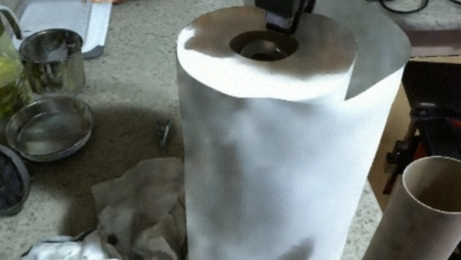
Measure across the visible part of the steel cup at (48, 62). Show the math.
Physical span ≈ 9.1 cm
Edges: (27, 64), (83, 60)
Apparent span = √((83 − 27)² + (64 − 60)²) = 56 px
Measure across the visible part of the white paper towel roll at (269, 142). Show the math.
Physical span ≈ 15.5 cm
Edges: (180, 111), (366, 176)
Apparent span = √((366 − 180)² + (176 − 111)²) = 197 px
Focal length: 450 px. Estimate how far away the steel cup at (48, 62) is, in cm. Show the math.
Distance from the camera = focal length × physical span ÷ apparent span = 450 × 9.1 ÷ 56 = 73.1 cm
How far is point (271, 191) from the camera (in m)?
0.323
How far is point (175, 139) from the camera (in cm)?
69.0
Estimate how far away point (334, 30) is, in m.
0.317
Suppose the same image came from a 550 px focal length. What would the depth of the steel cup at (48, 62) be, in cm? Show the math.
Distance from the camera = focal length × physical span ÷ apparent span = 550 × 9.1 ÷ 56 = 89.4 cm
